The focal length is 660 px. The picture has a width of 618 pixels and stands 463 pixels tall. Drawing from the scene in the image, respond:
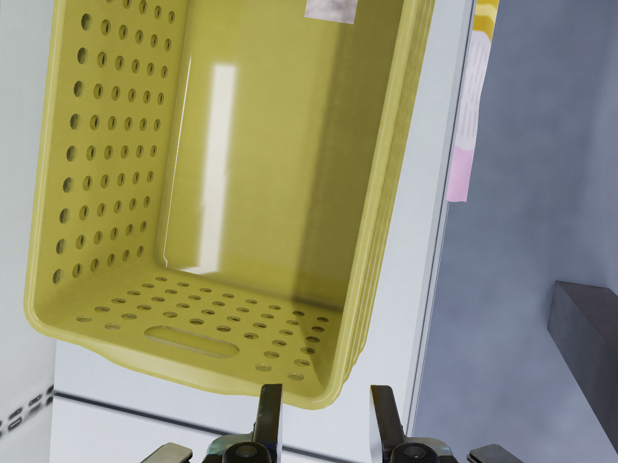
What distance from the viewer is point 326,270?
40.6 centimetres

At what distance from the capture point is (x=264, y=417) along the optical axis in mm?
186

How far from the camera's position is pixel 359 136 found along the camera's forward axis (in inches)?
15.32

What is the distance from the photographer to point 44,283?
0.333 m

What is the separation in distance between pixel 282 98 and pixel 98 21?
116 mm

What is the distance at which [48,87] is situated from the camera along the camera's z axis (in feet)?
1.012

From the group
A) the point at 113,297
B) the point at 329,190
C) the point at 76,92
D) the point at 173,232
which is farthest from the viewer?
the point at 173,232

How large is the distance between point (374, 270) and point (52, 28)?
19.1 centimetres

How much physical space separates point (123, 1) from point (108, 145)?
0.251 ft

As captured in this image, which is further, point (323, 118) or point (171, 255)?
point (171, 255)

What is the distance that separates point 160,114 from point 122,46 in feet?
0.190

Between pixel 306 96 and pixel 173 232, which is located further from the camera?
pixel 173 232

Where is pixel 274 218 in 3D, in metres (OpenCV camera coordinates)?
(-0.021, -0.008, 0.409)

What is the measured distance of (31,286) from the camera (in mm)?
327

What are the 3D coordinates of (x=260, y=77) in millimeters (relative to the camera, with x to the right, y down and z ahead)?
(-30, -94, 399)

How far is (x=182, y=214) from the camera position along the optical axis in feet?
1.391

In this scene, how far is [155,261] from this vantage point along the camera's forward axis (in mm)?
431
